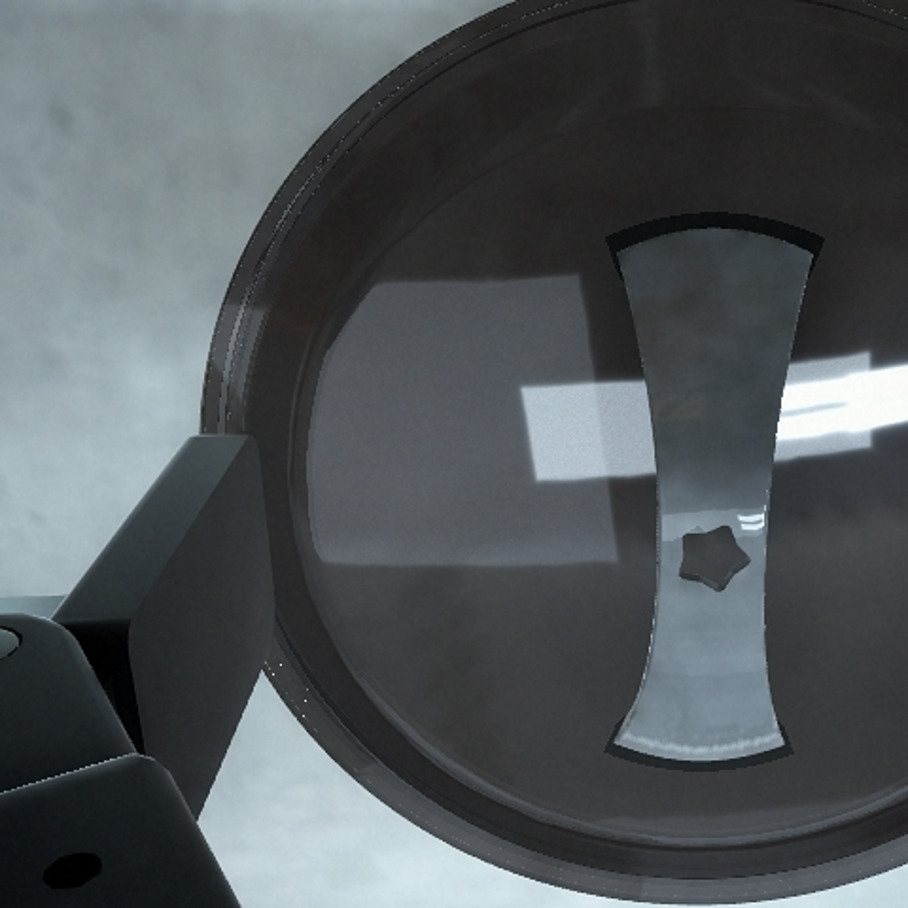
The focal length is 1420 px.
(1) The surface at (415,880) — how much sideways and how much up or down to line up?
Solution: left 0.028 m, then down 0.064 m
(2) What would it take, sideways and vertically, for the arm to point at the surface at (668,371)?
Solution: right 0.003 m, then up 0.012 m
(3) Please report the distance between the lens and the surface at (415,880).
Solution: roughly 0.185 m
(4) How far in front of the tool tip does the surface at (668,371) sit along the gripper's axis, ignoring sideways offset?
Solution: roughly 0.005 m
